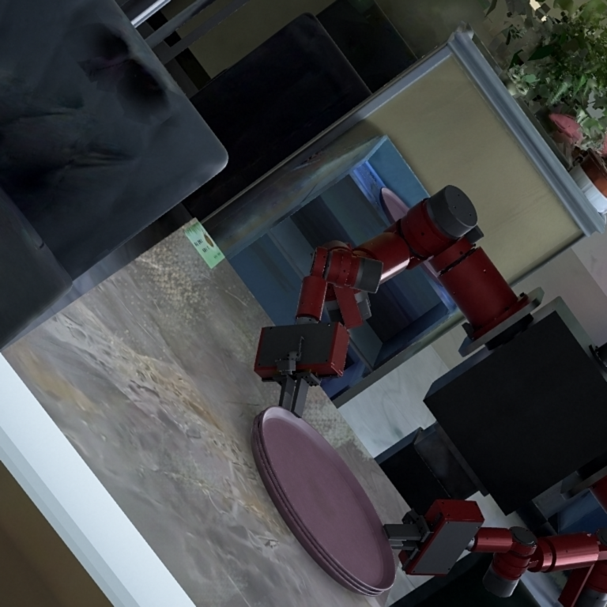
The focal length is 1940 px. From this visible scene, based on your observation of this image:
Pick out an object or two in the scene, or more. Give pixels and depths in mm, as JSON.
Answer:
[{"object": "purple round dish", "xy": [284, 442], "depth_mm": 3173}]

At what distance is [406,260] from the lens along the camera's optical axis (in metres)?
3.79

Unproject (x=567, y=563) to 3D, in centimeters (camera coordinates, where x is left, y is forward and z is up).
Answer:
(-47.2, 347.5, -46.6)

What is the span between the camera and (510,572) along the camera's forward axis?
3400mm

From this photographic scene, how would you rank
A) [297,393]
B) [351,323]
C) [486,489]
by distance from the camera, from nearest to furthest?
[297,393]
[351,323]
[486,489]

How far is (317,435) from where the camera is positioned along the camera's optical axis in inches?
129.62

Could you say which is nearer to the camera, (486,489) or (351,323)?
(351,323)

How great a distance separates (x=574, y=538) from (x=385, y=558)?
44.4 cm

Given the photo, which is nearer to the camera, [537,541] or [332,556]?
[332,556]

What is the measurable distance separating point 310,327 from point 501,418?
0.67m

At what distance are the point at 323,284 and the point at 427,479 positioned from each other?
67.7cm

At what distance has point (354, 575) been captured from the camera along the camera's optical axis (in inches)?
120.92

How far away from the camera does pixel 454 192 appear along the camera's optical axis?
3.81 metres

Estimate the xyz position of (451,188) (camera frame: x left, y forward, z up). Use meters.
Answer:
(-0.290, 3.808, 0.225)

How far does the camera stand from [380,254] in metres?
3.70

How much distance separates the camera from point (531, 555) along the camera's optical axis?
3.41 metres

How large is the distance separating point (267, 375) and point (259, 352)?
1.67 inches

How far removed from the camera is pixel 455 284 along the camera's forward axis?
12.480 ft
